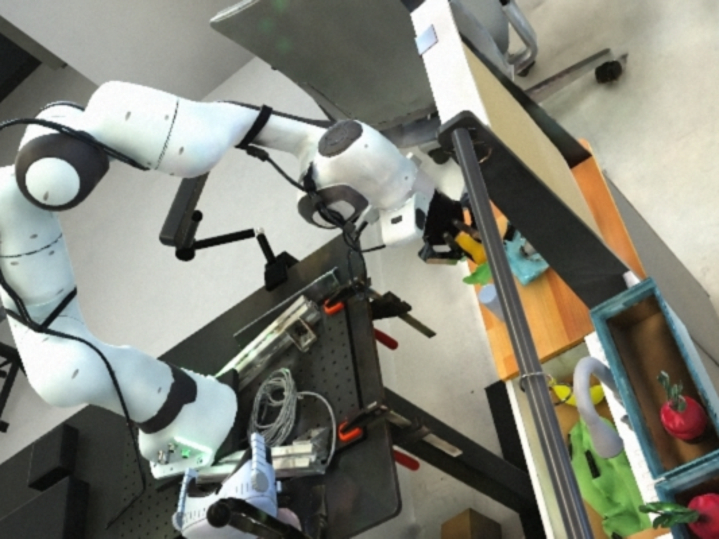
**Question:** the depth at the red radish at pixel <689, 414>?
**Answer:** roughly 1.03 m

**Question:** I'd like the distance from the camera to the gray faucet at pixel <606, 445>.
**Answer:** roughly 1.10 m

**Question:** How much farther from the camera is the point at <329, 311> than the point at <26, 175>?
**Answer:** roughly 0.44 m

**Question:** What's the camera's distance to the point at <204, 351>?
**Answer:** roughly 1.78 m

